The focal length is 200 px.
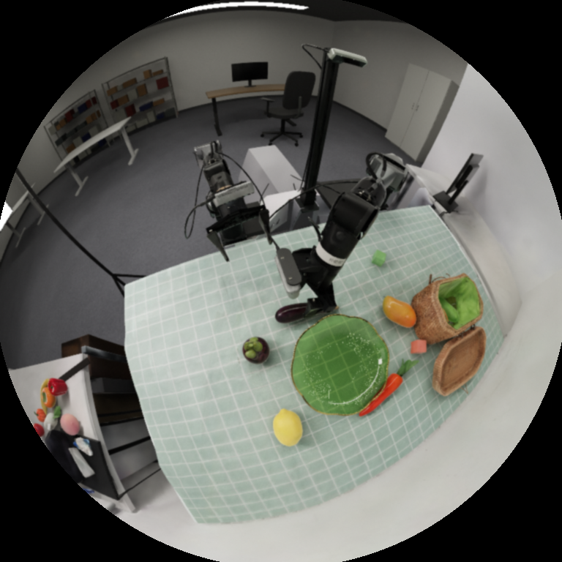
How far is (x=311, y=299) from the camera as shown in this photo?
1.179ft

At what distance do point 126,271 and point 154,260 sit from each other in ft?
1.002

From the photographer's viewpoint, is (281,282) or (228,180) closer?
(228,180)

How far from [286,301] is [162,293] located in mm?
364

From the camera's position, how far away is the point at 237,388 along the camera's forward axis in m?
0.414

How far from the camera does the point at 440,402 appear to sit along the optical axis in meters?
0.383

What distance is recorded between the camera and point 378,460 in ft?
1.057

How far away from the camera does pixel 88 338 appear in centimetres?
64.5

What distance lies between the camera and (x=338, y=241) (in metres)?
0.291

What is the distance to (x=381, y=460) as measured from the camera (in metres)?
0.321

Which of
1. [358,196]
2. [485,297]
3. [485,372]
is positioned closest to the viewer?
[358,196]

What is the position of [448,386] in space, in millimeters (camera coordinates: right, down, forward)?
(515, 326, 393)

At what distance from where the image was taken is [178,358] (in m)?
0.434

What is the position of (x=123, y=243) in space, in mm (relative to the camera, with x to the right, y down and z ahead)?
(-1550, -370, 1492)

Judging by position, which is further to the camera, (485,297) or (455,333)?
(485,297)

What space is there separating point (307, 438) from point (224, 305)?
1.316 ft

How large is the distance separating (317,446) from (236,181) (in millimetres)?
2182
